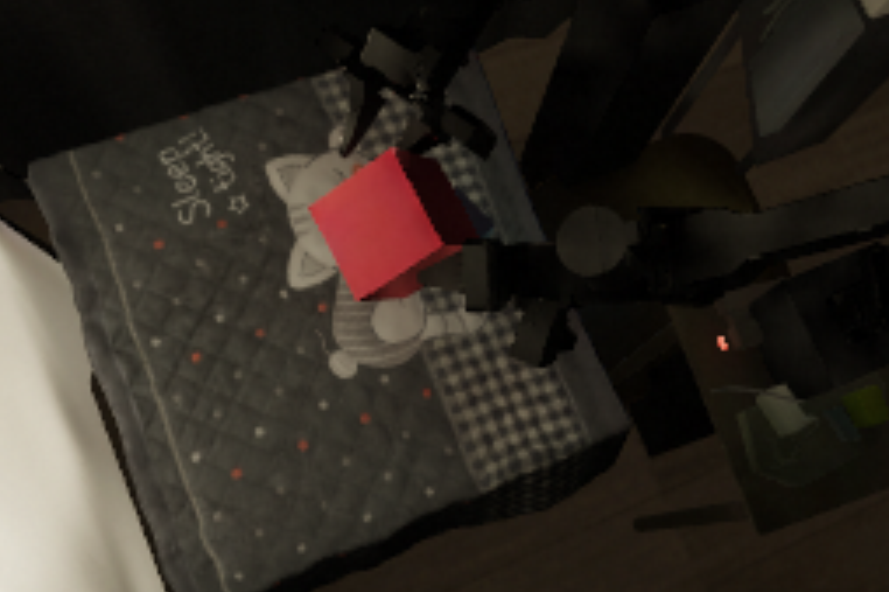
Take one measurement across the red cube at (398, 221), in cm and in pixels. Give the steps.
Real size ≈ 13.5 cm
Opposite edges: (333, 258), (454, 191)
Apparent size = √((454 − 333)² + (258 − 191)²) = 138 px
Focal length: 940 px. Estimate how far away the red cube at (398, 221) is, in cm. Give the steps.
Depth = focal length × real size / apparent size = 940 × 13.5 / 138 = 92.0 cm
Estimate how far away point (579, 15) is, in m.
1.356
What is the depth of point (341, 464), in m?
0.970
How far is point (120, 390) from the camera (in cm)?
94.9
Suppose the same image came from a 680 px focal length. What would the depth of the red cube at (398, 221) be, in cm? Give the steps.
Depth = focal length × real size / apparent size = 680 × 13.5 / 138 = 66.5 cm
